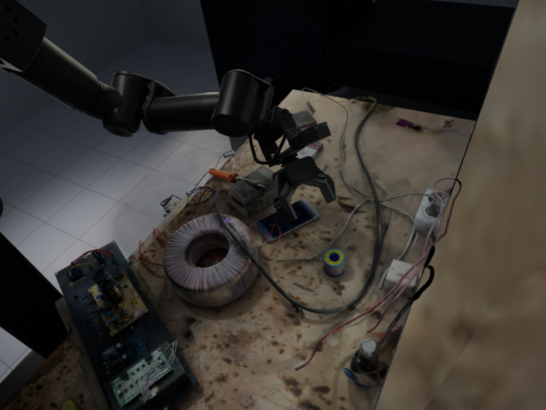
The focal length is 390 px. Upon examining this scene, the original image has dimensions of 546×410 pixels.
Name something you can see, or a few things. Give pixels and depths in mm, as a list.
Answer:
- toroidal transformer (229, 279): 792 mm
- orange soldering iron (213, 171): 1107 mm
- dark grey cable (375, 263): 855 mm
- grey heat sink (238, 195): 983 mm
- solder wire spool (337, 261): 831 mm

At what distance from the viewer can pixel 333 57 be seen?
176.9 centimetres

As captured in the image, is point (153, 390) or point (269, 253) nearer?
point (153, 390)

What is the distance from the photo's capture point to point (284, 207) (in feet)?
2.488

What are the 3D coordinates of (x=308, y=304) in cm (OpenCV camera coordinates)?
(7.4, 21.1, 82.0)

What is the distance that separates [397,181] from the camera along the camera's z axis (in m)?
1.020

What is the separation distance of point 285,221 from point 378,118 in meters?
0.503

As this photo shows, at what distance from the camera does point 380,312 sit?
0.787 m

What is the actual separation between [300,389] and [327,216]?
1.361 ft

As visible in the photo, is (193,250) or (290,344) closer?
(290,344)

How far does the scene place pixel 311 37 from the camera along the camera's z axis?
1.763 m

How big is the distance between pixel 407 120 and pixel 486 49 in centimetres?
68.3

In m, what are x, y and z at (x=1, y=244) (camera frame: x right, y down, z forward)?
(-0.632, 0.091, 0.896)

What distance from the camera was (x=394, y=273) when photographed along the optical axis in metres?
0.798

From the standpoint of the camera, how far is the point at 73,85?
72.2 cm

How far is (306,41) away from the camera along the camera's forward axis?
179.2 centimetres

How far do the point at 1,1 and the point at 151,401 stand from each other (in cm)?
67.3

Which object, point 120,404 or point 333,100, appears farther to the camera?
point 333,100
